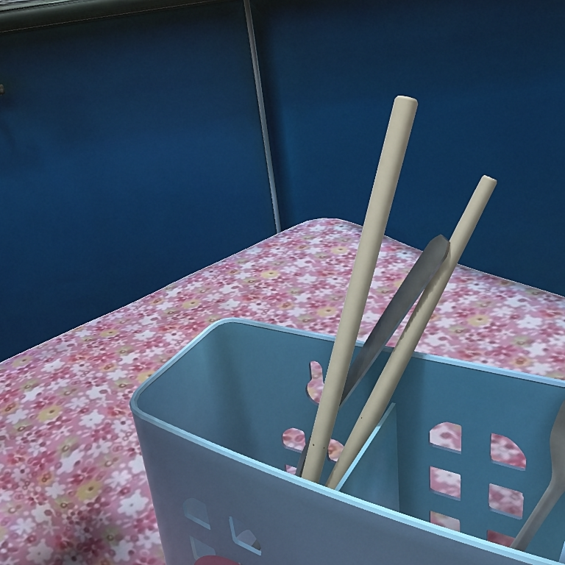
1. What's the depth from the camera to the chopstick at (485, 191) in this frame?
7.8 inches
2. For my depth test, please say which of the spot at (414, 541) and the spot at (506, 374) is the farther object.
The spot at (506, 374)
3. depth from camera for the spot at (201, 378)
9.7 inches
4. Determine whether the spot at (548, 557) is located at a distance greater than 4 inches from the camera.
Yes
